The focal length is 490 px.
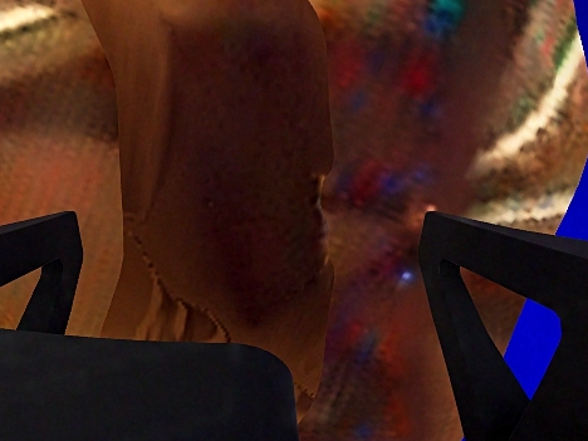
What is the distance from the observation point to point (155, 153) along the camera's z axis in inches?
4.75

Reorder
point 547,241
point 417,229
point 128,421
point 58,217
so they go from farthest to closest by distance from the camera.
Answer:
point 417,229 > point 58,217 > point 547,241 > point 128,421

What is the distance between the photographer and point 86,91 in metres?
0.144

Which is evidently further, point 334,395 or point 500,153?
point 334,395

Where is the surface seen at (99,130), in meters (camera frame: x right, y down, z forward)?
(-0.064, -0.029, 0.149)

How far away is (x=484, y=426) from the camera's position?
9.1 centimetres

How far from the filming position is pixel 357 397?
164mm

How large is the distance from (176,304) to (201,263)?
1.4cm

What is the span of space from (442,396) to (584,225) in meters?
0.088

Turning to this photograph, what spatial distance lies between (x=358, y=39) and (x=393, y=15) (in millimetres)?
13

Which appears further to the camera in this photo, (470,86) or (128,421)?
(470,86)

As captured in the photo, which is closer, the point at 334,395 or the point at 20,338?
the point at 20,338

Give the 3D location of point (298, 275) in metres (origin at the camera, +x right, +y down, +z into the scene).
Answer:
(0.001, 0.016, 0.139)

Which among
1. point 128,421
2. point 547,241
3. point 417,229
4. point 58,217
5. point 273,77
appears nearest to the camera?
point 128,421

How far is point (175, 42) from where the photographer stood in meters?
0.117

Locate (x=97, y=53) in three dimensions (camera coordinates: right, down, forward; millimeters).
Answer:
(-62, -53, 139)

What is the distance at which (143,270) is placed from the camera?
12.6 centimetres

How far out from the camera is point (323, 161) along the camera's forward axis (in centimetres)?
13.3

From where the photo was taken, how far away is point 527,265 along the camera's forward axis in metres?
0.078

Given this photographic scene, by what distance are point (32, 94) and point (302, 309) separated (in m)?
0.110

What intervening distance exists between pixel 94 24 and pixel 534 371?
8.29 inches

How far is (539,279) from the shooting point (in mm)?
74

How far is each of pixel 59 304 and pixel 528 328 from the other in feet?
0.631
